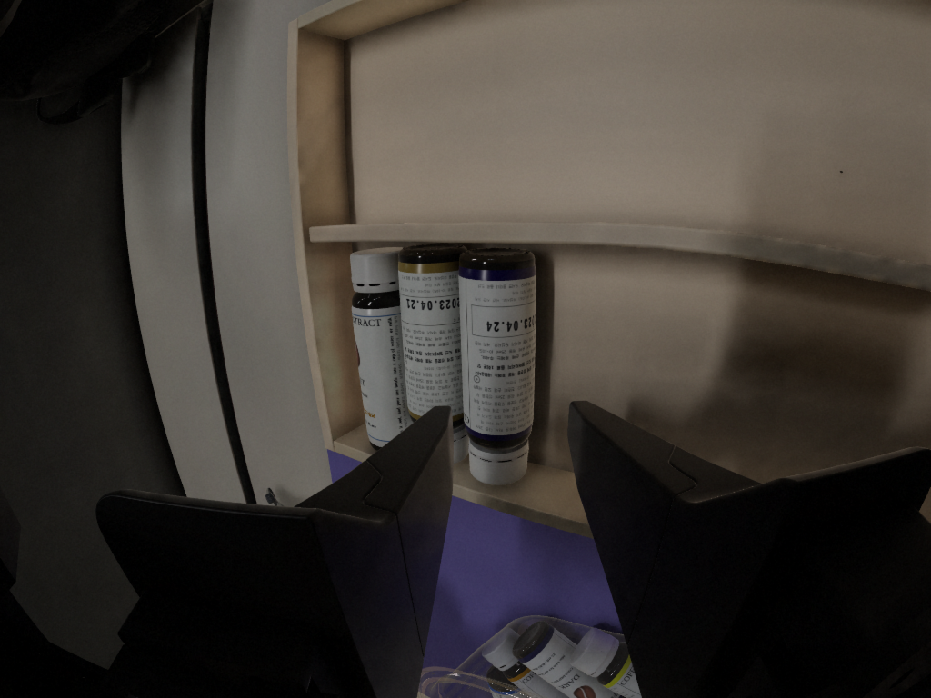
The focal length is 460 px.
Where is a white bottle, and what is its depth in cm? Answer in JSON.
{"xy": [505, 333], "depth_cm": 13.3}
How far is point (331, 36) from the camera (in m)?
0.146
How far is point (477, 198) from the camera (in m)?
0.147
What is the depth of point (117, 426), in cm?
36.3
